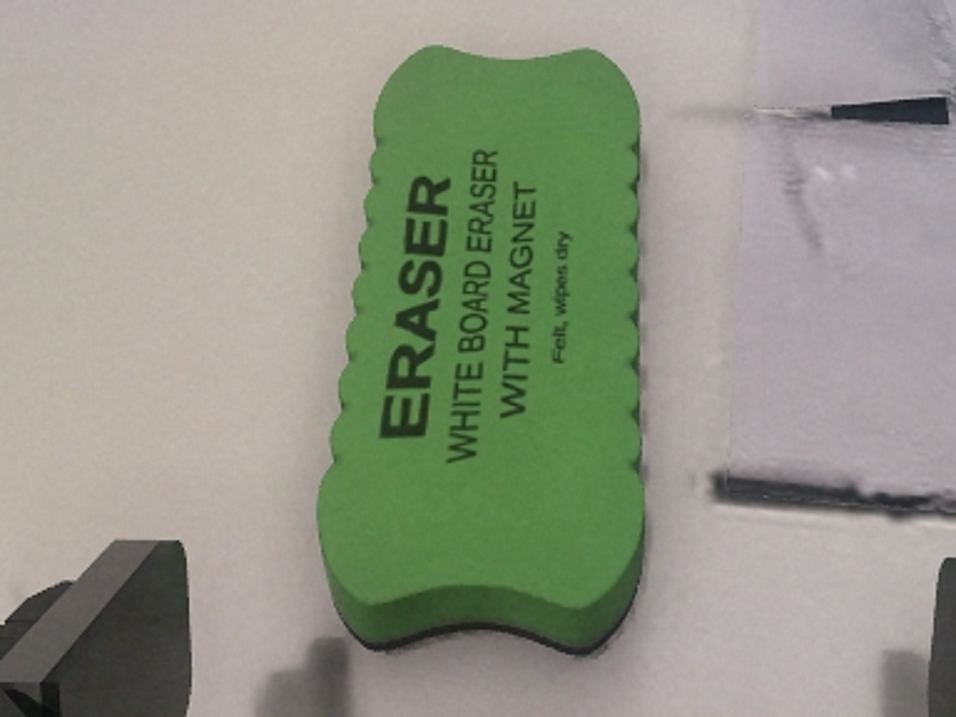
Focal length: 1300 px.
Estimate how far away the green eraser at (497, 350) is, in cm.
22.6
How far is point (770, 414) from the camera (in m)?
0.24
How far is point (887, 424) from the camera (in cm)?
24.1
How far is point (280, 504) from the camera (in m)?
0.23
